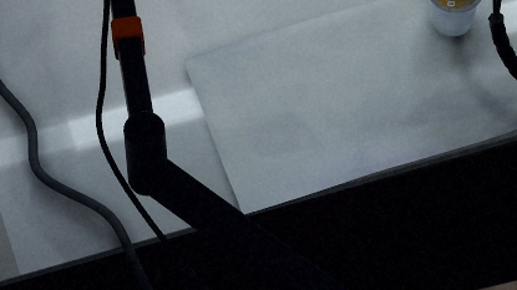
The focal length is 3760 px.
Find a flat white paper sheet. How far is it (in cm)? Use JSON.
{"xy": [307, 85], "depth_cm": 331.8}
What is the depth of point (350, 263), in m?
3.40
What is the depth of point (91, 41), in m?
3.35
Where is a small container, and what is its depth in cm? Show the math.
Position in the image: (455, 13)
Endpoints: (431, 1), (479, 1)
Size in the image = 479 - 431 = 48 px
Real size ≈ 4.3 cm
Distance = focal length · real size / size in the image = 3760 · 4.3 / 48 = 336.8 cm
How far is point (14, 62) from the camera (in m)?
3.33
